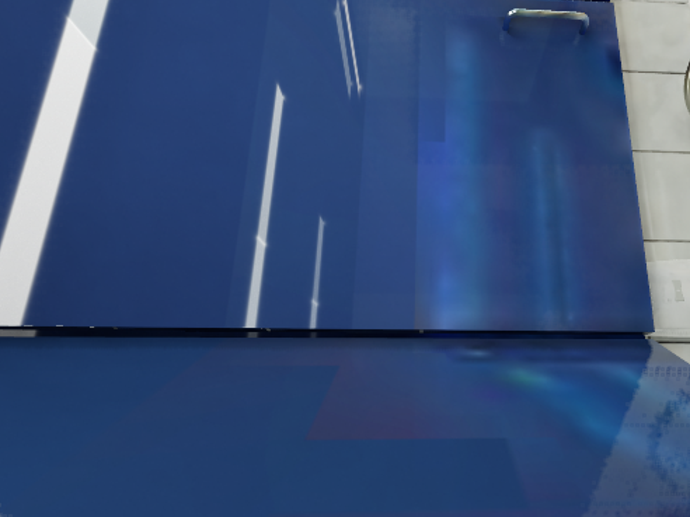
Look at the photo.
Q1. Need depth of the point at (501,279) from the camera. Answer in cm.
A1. 50.9 cm

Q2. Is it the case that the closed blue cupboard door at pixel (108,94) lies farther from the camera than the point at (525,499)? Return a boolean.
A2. true

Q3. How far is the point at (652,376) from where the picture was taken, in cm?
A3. 37.4 cm

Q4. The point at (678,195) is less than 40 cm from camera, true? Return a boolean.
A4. false

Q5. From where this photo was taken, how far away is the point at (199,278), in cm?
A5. 56.5 cm

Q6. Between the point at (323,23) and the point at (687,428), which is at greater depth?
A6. the point at (323,23)

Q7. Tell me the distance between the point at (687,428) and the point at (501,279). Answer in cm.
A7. 24.9 cm

